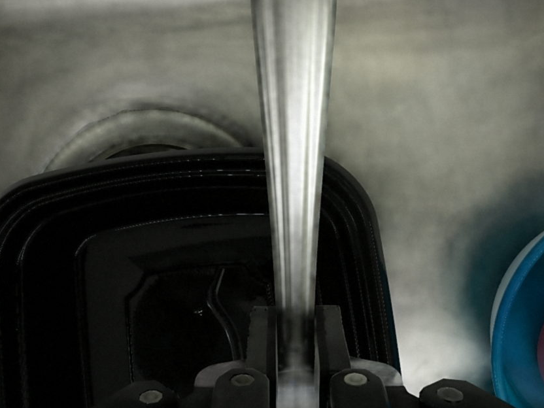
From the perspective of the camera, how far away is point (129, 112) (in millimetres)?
289

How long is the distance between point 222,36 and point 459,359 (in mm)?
171

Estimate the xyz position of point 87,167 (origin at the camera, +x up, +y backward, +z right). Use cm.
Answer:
(1.3, -24.0, -6.6)

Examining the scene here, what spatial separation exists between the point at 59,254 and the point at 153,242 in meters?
0.039

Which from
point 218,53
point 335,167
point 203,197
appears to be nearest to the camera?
point 335,167

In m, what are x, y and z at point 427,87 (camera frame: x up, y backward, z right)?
(0.049, -0.280, 0.066)

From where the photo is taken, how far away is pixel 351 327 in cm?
24.9

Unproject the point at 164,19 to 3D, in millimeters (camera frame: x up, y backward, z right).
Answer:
(78, -281, -45)

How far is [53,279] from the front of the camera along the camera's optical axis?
0.275 meters

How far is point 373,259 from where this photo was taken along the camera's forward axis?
23.4 cm

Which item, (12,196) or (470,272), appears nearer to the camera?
(12,196)

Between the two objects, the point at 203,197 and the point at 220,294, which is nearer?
the point at 203,197

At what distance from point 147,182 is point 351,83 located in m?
0.098

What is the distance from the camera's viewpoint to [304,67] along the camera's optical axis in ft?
0.514

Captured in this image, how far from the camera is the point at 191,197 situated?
260 millimetres

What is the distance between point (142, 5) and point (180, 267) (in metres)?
0.112

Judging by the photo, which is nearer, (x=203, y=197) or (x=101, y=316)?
(x=203, y=197)

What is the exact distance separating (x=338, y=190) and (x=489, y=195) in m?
0.082

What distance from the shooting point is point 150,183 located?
0.801 feet

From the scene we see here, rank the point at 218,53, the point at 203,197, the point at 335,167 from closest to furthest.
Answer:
the point at 335,167, the point at 203,197, the point at 218,53

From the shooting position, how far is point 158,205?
268mm

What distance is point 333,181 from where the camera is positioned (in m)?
0.235

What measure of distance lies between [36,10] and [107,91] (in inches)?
1.71
